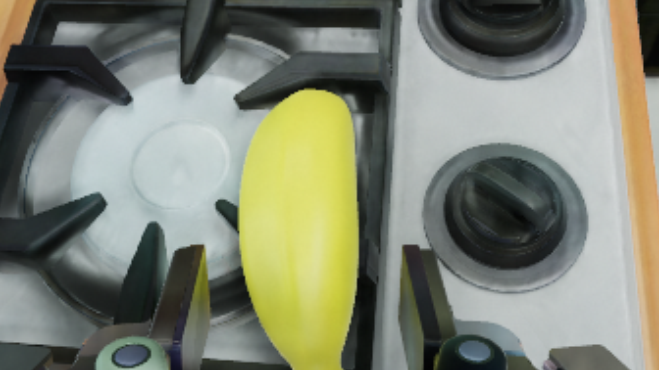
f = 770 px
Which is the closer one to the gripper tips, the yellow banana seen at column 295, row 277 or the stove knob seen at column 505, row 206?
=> The yellow banana
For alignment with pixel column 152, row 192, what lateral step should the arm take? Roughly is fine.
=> Left 5 cm
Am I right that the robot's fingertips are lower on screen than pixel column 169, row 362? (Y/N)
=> N
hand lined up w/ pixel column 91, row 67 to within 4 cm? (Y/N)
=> N
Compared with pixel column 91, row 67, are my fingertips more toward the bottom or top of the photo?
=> Bottom
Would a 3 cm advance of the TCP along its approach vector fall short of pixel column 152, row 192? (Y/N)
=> Y
